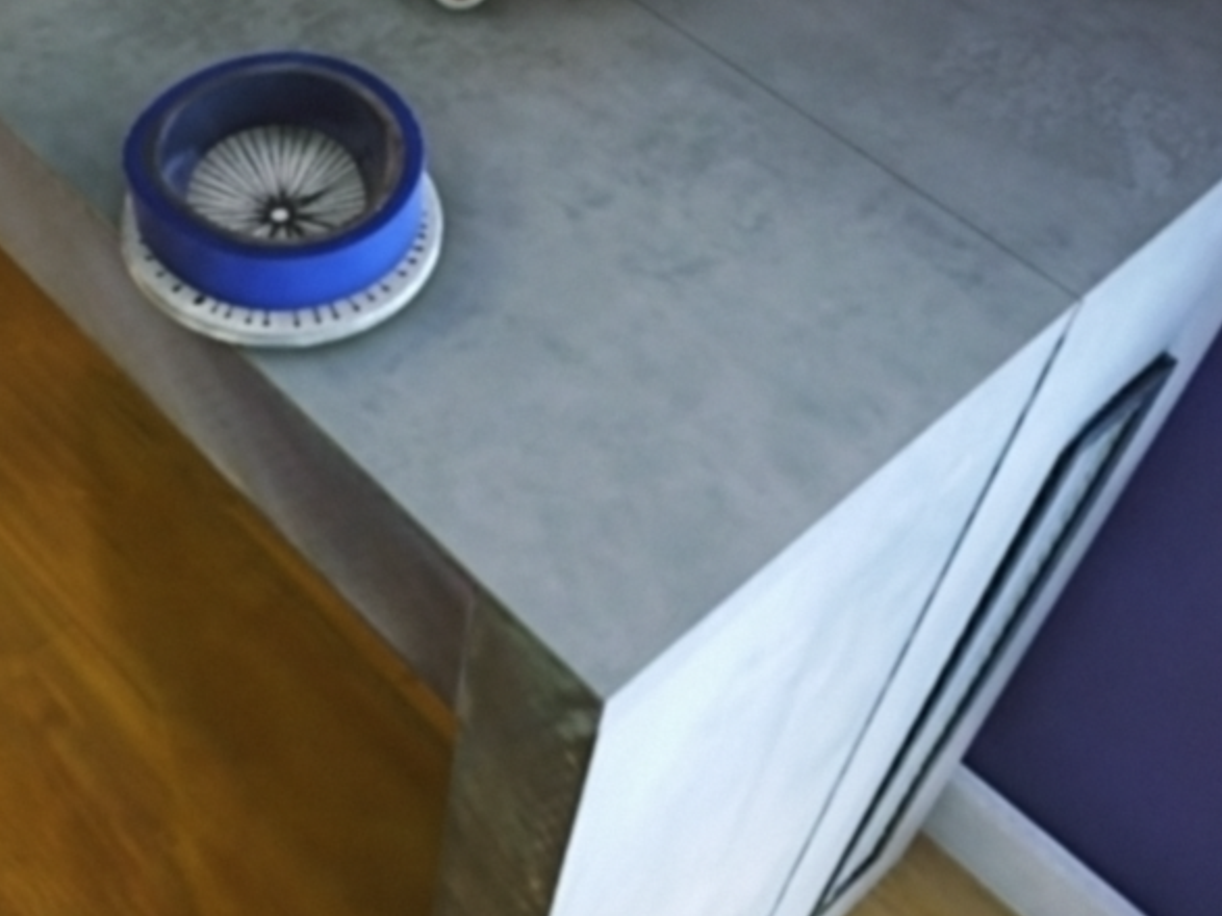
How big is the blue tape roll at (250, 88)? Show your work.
True size ≈ 9.4 cm
Edges: (133, 211), (424, 153)
Apparent size = sqrt((424 - 133)^2 + (211 - 153)^2) = 297 px
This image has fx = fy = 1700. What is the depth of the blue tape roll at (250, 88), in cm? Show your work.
Distance = focal length * true size / apparent size = 1700 * 9.4 / 297 = 53.8 cm
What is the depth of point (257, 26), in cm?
63.1
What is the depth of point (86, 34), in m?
0.625
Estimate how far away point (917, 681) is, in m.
0.797
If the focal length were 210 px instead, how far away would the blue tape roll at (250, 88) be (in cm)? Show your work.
Distance = focal length * true size / apparent size = 210 * 9.4 / 297 = 6.6 cm
